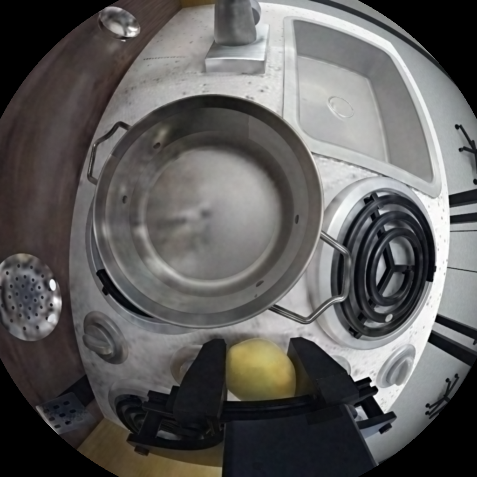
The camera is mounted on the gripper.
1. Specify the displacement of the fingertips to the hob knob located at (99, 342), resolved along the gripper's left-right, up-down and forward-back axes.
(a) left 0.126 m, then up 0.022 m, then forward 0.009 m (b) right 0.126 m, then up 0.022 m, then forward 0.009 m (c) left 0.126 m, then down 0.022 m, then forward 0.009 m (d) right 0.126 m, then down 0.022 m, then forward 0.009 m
c
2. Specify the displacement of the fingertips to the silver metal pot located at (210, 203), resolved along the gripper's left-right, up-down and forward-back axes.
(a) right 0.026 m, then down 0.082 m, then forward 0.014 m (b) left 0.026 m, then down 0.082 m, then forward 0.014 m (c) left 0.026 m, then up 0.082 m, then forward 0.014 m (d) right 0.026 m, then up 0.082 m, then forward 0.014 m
c
